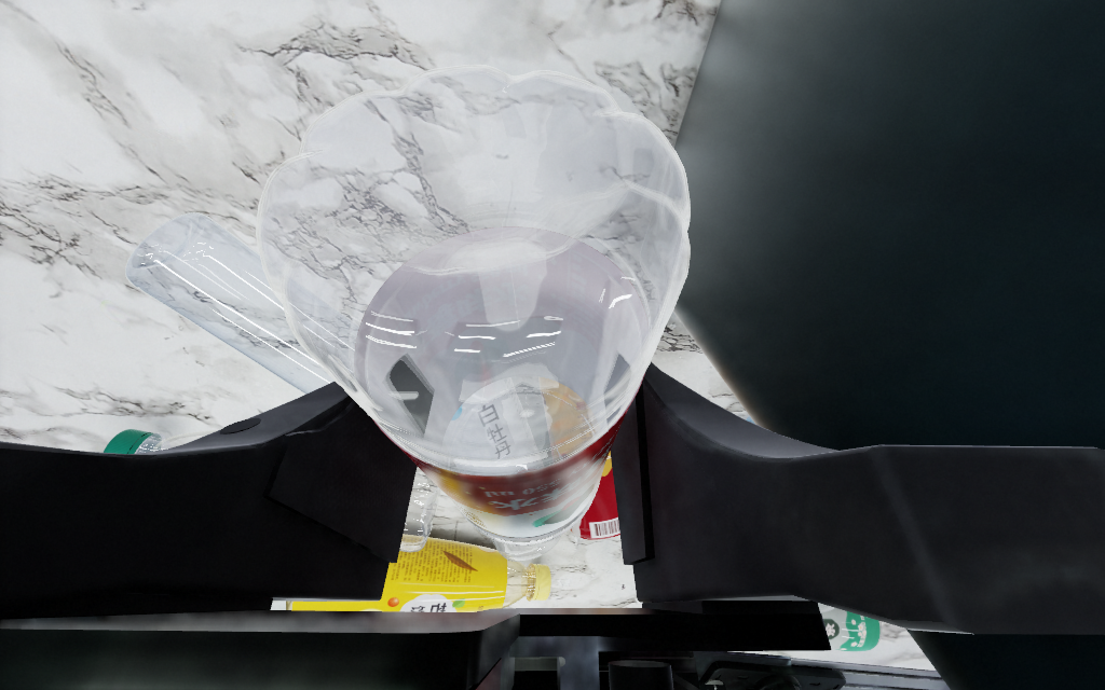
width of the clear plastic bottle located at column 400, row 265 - 5.6 centimetres
